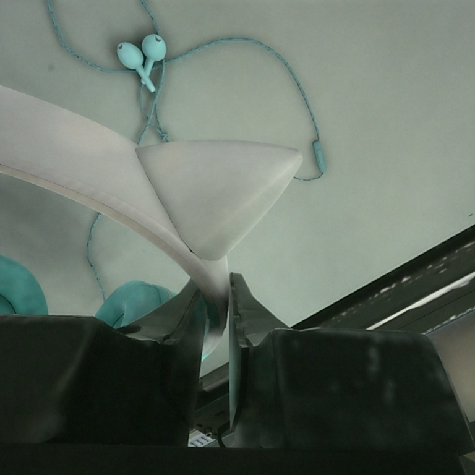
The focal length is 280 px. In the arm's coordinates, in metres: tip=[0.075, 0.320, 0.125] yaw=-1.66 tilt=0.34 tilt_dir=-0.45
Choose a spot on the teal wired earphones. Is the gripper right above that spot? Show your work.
Teal wired earphones: pixel (131, 52)
Going straight down, the gripper lands at: (207, 187)
Gap right in the picture ≈ -0.048 m
Gap up in the picture ≈ 0.095 m
Picture right, in the arm's axes = (cos(yaw), sin(yaw)) = (cos(-1.66), sin(-1.66)) = (-0.089, -0.996)
Picture up, in the arm's axes = (-sin(yaw), cos(yaw)) = (0.996, -0.089)
Move = gap right × picture right + gap up × picture up = -0.048 × (-0.089, -0.996) + 0.095 × (0.996, -0.089) = (0.099, 0.039) m
New position = tip + move = (0.075, 0.320) + (0.099, 0.039) = (0.174, 0.359) m
Length of the move = √(0.099² + 0.039²) = 0.106 m
Lined up (within 0.02 m)? 0.106 ≥ 0.02, so no
